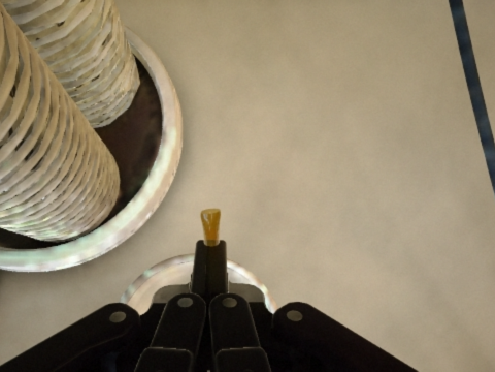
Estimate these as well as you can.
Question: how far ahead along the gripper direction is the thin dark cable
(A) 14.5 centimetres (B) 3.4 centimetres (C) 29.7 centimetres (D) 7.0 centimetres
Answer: D

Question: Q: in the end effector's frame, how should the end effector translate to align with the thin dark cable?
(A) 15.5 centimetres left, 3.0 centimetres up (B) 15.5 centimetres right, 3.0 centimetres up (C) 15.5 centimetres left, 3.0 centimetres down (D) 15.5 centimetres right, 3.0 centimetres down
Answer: B

